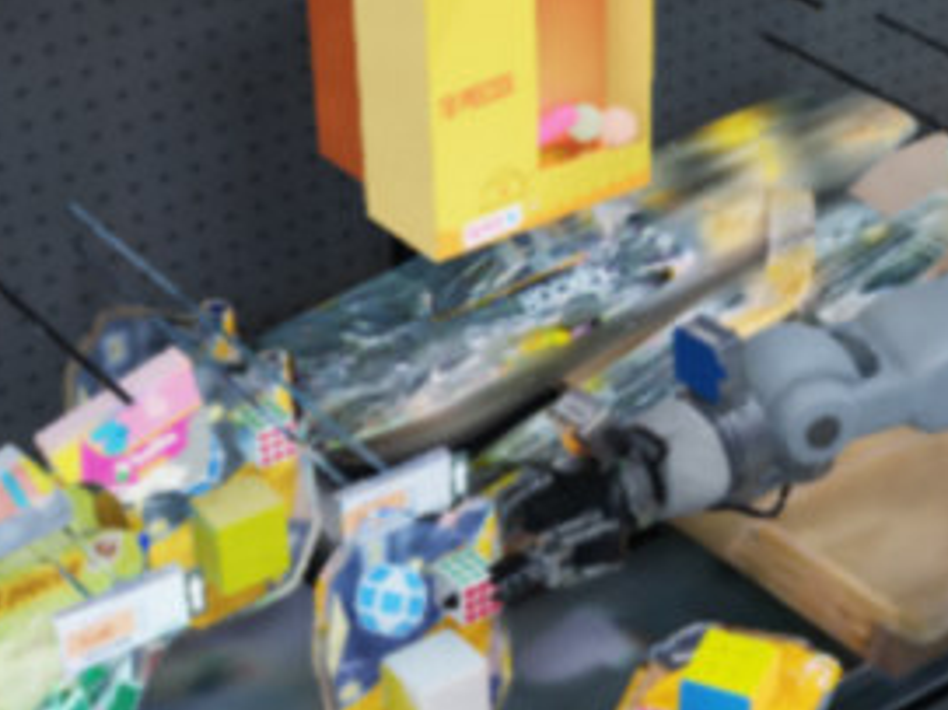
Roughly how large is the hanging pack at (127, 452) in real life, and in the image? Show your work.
True size ~ 8.1 cm
Edge pixels: (82, 482), (202, 404)
Size in pixels = sqrt((202 - 82)**2 + (482 - 404)**2) = 143 px
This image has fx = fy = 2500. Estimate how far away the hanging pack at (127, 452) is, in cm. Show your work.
Depth = focal length * true size / size in pixels = 2500 * 8.1 / 143 = 141.6 cm
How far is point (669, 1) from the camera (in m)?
2.08
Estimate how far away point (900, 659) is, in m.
1.79
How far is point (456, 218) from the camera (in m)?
1.50
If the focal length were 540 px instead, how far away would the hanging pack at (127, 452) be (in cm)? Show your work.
Depth = focal length * true size / size in pixels = 540 * 8.1 / 143 = 30.6 cm
